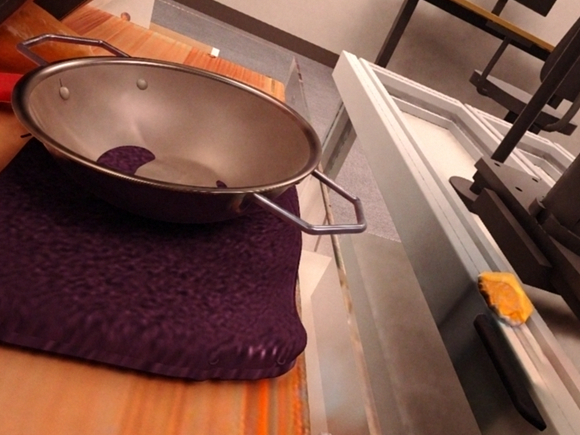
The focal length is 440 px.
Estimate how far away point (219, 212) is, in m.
0.139
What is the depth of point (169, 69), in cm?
19.2
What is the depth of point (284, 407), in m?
0.129
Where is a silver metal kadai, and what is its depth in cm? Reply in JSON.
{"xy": [84, 113], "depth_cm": 17.0}
